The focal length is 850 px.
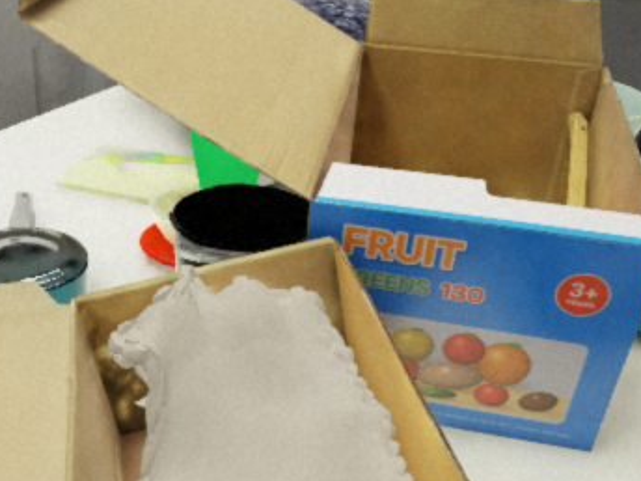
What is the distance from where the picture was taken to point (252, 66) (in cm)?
59.2

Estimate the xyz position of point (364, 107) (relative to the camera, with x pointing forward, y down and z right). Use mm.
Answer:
(765, -118, 38)

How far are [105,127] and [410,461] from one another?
706 millimetres

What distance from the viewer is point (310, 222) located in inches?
20.16

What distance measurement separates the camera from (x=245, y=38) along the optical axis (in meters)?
0.618

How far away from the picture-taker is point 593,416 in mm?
555

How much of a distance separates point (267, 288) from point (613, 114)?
0.323 m

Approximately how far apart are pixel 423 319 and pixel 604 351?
4.25 inches

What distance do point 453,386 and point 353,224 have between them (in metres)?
0.134

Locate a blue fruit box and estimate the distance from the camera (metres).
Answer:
(468,291), 0.520 metres

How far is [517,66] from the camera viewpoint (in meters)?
0.727

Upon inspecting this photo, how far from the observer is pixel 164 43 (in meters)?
0.546

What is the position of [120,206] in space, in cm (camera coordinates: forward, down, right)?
(83.1, -3.4, -19.8)

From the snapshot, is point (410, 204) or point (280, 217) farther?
point (280, 217)

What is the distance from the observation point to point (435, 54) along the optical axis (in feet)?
2.401

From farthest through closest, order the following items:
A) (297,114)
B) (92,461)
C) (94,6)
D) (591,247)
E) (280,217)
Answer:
(280,217) > (297,114) > (94,6) > (591,247) > (92,461)

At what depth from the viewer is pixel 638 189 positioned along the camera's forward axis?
568mm

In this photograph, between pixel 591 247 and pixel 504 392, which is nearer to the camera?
pixel 591 247
